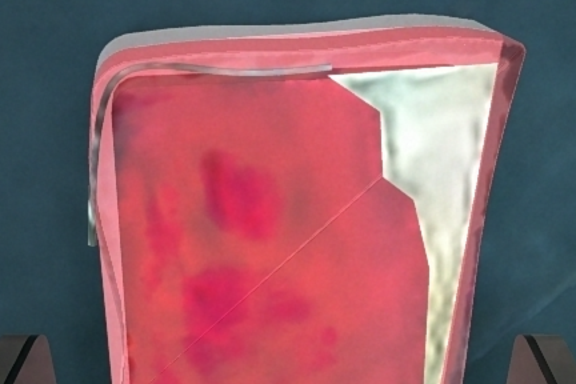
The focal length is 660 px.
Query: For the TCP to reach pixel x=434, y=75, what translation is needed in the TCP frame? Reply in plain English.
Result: 29 mm to the right, 50 mm up and 19 mm forward in the hand's frame.
